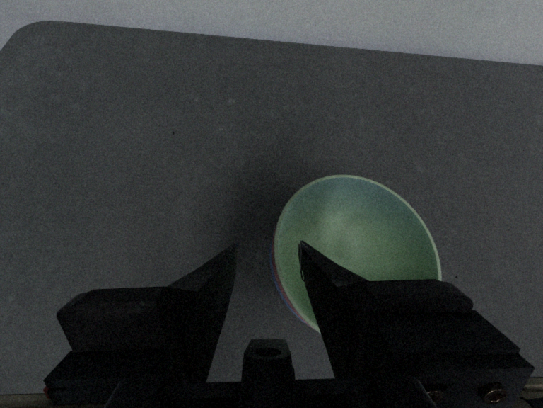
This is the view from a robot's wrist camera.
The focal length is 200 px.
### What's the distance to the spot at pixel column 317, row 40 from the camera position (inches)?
18.5

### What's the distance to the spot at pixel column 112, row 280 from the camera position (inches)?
9.7

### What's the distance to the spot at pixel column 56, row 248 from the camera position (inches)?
10.0

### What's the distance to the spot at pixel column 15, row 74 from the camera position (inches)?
13.9

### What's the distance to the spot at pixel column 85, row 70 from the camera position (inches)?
14.6

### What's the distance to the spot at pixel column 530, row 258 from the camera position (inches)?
12.4

